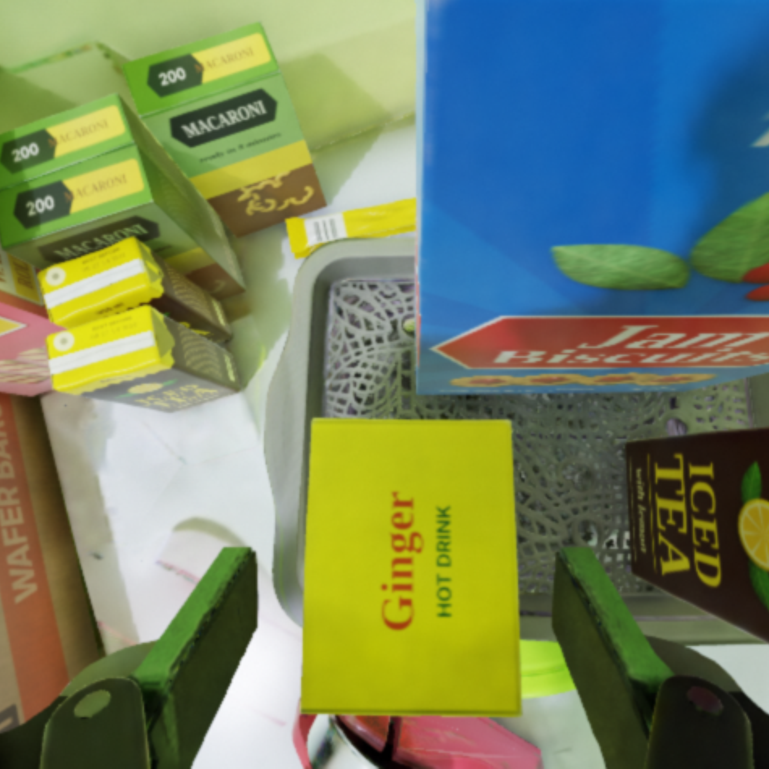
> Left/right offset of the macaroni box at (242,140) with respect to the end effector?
11.6 centimetres to the left
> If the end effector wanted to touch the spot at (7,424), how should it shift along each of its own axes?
32.8 centimetres to the left, 3.9 centimetres down and 24.1 centimetres forward
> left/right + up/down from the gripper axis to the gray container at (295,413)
5.3 centimetres to the left and 1.4 centimetres up
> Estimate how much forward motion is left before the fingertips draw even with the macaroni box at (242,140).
approximately 23.0 centimetres
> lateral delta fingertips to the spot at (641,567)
10.3 centimetres to the right
